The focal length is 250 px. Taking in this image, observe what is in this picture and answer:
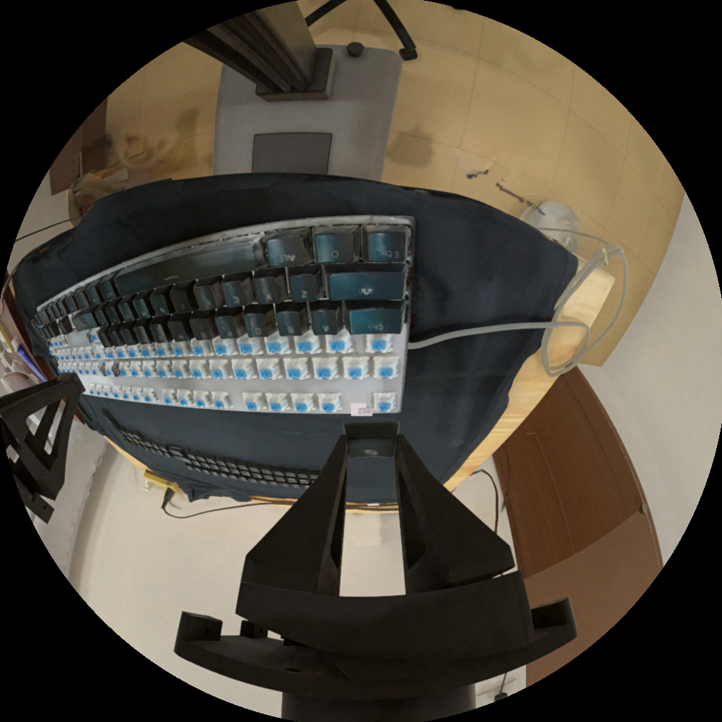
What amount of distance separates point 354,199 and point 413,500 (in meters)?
0.138

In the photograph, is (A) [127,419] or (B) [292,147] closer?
(A) [127,419]

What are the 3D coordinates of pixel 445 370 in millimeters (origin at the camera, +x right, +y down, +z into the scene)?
(68, 8, 194)

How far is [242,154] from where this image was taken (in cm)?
44.2

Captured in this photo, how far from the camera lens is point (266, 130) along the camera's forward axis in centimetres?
40.4

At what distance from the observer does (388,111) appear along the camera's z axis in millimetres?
390

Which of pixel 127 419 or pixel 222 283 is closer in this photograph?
pixel 222 283

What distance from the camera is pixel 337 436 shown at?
0.859ft

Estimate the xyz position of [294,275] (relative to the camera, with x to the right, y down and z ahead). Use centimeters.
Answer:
(-3.2, -4.1, 11.3)

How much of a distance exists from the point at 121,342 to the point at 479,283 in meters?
0.261

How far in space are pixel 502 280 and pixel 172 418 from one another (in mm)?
371

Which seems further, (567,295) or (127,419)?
(127,419)

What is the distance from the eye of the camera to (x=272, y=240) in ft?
0.339

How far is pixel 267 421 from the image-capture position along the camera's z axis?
24.4 centimetres

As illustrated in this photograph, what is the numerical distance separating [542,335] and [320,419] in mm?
213

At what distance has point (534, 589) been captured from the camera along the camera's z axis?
1.204 feet

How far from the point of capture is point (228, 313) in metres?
0.125
